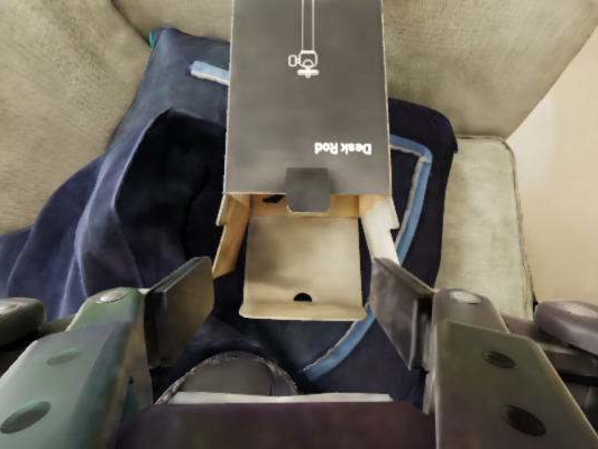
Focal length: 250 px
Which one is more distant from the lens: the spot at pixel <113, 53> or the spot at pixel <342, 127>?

I'd go with the spot at pixel <113, 53>.

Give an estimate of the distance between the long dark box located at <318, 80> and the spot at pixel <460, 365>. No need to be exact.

Approximately 15 cm.

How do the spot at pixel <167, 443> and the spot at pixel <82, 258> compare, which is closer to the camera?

Looks like the spot at pixel <167, 443>.

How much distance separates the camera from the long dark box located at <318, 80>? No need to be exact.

Depth: 14 cm.

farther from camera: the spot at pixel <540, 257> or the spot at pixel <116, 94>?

Probably the spot at pixel <540, 257>.

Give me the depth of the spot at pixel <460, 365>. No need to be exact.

Roughly 3 cm.

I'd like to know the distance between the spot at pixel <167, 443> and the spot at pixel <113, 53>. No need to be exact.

My estimate is 40 cm.

